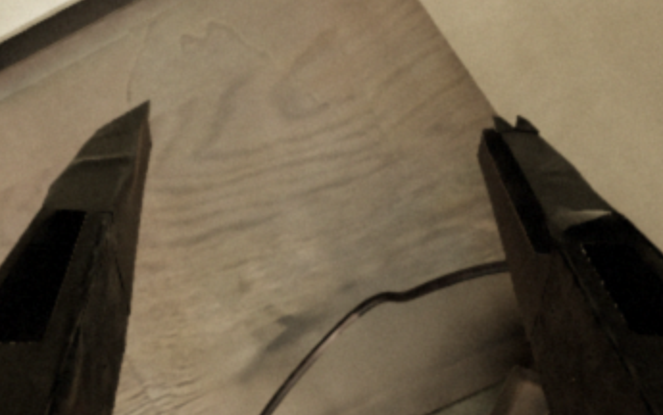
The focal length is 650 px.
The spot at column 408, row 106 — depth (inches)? 23.3 inches.
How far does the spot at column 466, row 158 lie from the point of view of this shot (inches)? 23.9 inches.
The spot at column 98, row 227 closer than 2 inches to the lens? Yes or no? No.
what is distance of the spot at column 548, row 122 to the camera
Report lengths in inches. 14.5 inches.
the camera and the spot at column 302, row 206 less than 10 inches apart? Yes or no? No.
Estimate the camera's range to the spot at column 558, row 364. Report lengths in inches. 3.6 inches.
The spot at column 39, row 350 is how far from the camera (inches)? 2.8 inches.
